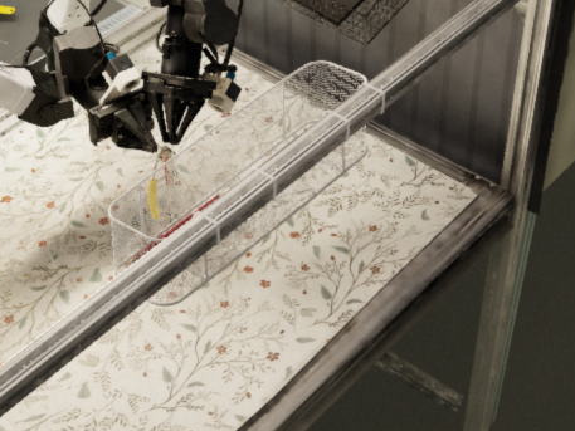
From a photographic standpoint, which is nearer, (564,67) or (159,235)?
(159,235)

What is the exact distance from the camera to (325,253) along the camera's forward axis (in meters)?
2.129

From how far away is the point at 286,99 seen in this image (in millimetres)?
2408

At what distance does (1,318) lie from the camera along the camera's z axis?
2.018 meters

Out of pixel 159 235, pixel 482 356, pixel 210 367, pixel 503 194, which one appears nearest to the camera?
pixel 159 235

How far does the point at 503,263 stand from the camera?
2373 millimetres

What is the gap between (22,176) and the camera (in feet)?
7.374

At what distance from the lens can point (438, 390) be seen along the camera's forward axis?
2.707 metres

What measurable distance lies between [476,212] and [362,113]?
0.617 metres

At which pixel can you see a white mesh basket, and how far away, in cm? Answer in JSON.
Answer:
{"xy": [272, 147], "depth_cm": 177.1}

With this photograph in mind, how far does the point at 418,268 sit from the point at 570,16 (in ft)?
1.496

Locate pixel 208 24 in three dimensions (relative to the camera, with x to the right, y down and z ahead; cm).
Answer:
(-11.1, -26.8, 187.9)

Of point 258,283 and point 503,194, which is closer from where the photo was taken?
point 258,283

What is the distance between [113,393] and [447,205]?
0.649 meters

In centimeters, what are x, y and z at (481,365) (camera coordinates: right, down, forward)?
(37.7, 29.1, 260.3)

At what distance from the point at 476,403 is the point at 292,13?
875 mm

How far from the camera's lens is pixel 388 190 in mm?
2238

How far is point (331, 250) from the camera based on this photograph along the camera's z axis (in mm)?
2133
